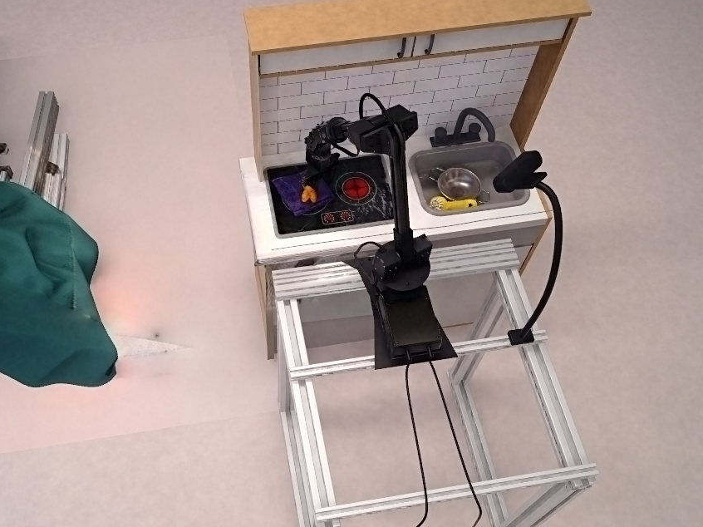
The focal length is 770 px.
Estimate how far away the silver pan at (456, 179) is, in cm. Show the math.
Actual size ≈ 7.7 cm
Opposite edges: (458, 201), (460, 168)
Size in the image = sqrt((460 - 458)^2 + (201 - 168)^2) = 33 px
Depth = focal length * actual size / size in the image = 770 * 7.7 / 33 = 179.7 cm
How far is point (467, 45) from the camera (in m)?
1.462
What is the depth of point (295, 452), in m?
1.908
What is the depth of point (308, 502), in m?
1.833
